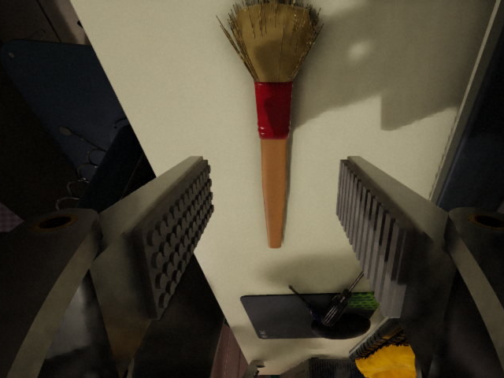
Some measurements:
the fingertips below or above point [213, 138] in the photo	below
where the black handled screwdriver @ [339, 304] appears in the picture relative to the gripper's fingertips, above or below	below
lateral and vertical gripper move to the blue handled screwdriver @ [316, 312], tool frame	right 56 millimetres; down 264 millimetres
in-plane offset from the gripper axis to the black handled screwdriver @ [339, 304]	right 80 millimetres; down 223 millimetres
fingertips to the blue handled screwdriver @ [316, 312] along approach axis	209 millimetres
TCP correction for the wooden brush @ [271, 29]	left 1 millimetre; up 57 millimetres
